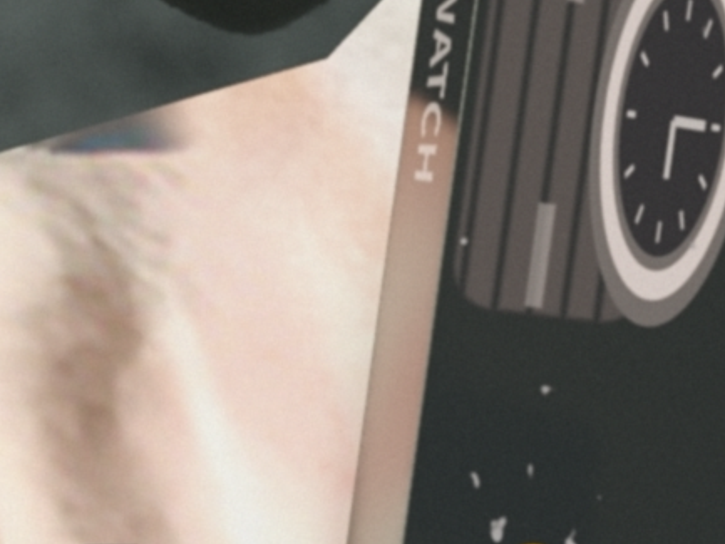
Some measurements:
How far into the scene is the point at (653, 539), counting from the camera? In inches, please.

8.8 inches.

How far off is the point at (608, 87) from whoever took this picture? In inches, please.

8.5 inches.

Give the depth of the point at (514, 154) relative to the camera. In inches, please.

8.4 inches.

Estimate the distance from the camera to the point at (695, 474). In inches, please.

8.8 inches.

